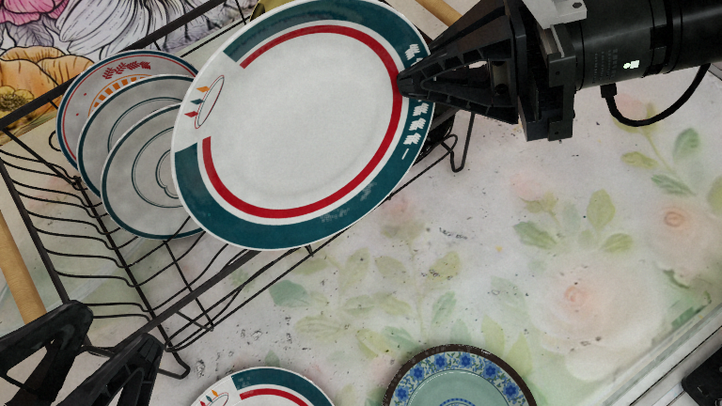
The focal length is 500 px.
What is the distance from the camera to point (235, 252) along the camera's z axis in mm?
602

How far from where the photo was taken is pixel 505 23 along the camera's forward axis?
0.285 meters

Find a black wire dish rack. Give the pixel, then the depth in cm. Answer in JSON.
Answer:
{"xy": [43, 252], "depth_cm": 46.3}

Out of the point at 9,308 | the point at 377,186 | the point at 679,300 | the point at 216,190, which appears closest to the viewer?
the point at 216,190

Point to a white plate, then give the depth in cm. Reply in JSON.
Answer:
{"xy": [300, 99], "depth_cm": 30.5}

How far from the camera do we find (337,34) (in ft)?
0.952

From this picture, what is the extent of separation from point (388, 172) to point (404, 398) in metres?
0.255

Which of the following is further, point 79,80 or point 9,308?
point 9,308

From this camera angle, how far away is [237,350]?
54.8 cm

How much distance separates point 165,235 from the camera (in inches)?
22.87

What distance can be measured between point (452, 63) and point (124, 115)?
14.93 inches

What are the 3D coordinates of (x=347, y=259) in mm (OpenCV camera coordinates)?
(-16, 66, 585)

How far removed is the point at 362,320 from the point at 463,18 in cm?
34.8

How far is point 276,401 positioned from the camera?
0.516 m

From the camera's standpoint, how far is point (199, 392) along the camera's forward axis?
531 mm

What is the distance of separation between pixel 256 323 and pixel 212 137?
0.322 metres

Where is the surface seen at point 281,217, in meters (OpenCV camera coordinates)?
(-0.056, 0.010, 0.354)

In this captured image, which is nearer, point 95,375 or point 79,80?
point 95,375

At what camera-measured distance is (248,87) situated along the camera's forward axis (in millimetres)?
283
